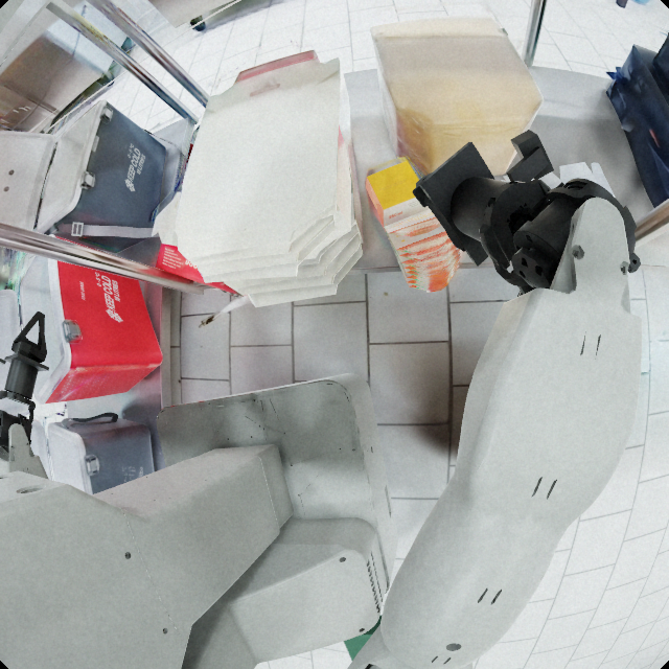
The depth at the spot at (42, 486) is 18.5 cm.
In this image, the depth of the white flat cartons at (312, 269) is roughly 55.9 cm.
The camera sees the spot at (516, 280) at a depth of 19.1 cm.
In this image, the depth of the spot at (69, 277) is roughly 56.1 cm.
The distance between the camera and the spot at (239, 133) comes out to 47.6 cm.
The estimated depth of the spot at (540, 397) from the camera is 12.8 cm.
From the viewpoint of this photo, the spot at (188, 564) is 28.4 cm away.
The depth at the spot at (54, 446) is 60.7 cm.
